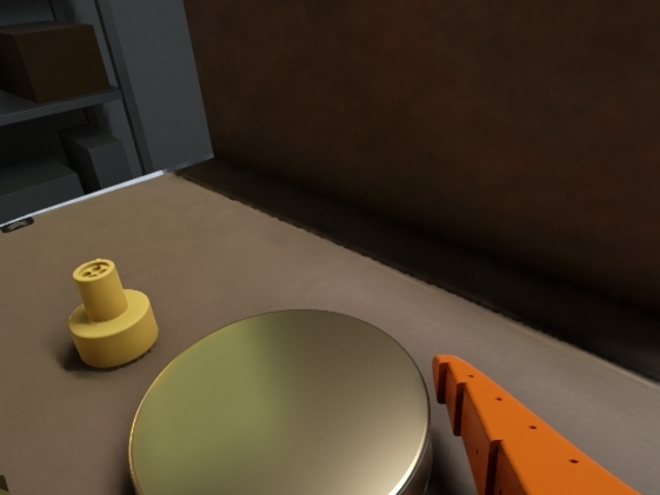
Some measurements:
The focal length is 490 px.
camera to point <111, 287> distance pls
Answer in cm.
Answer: 15.4 cm
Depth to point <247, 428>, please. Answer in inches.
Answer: 4.5 in
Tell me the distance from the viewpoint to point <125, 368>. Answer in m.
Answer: 0.160 m
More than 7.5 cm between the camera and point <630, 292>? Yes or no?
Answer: yes
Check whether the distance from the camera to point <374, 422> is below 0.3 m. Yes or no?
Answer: yes
